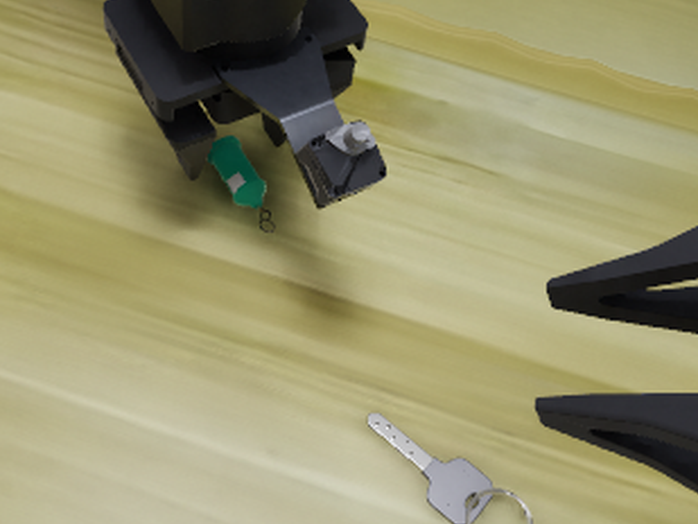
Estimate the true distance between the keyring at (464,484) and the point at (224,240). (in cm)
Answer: 16.0 cm.
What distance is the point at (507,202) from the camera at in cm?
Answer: 54.9 cm.
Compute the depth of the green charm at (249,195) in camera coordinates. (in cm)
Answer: 51.5 cm.
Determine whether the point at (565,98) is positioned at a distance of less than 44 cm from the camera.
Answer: No.
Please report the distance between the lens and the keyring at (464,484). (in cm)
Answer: 46.4 cm.
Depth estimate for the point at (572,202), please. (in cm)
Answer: 55.4 cm.
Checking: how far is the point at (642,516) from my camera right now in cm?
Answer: 47.0 cm.
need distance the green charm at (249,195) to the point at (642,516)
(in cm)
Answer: 22.7 cm.
